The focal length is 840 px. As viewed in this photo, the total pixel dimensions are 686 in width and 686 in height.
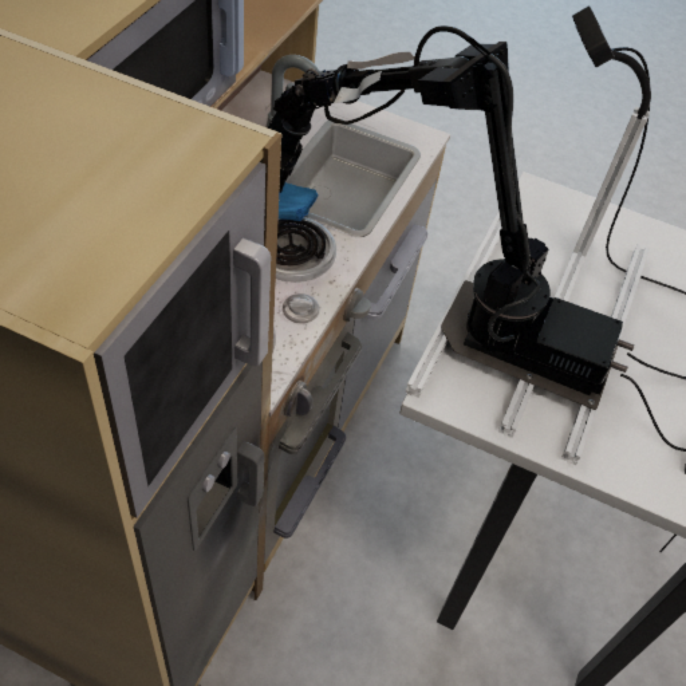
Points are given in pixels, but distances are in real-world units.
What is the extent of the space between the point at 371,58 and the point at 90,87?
82.14 inches

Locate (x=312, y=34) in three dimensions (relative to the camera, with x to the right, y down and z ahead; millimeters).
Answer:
(-53, -547, 1488)

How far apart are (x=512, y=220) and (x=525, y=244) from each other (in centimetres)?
3.8

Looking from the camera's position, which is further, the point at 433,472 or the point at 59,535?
the point at 433,472

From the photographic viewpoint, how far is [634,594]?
1.649m

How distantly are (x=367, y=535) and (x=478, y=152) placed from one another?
1.285 metres

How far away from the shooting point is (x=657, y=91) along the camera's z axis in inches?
108.46

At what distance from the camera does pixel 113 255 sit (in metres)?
0.655

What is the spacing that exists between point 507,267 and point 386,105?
25.0cm

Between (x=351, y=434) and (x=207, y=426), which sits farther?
(x=351, y=434)

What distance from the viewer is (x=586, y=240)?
1.255 m

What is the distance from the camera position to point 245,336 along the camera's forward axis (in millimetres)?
888

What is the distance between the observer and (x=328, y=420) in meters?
1.592

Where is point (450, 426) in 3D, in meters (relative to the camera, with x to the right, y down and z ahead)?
(0.139, 0.108, 1.082)

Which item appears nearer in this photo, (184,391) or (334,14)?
(184,391)

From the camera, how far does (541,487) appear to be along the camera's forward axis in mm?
1782

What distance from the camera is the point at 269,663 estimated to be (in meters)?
1.503
